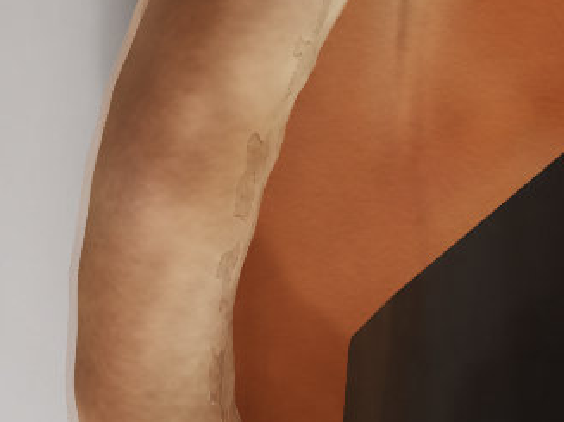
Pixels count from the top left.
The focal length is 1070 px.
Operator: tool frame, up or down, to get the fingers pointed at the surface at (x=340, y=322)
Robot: In the gripper's own frame, pointing straight at the surface at (x=340, y=322) requires the gripper to move down.
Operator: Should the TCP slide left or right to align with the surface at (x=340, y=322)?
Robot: I'm going with right.
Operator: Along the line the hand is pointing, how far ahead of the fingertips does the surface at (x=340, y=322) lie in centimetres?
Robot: The surface at (x=340, y=322) is 5.5 cm ahead.
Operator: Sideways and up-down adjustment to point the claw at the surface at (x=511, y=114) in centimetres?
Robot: 5.5 cm to the right and 0.5 cm up, then it's aligned.
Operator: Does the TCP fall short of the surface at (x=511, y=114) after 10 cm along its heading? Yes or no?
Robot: no
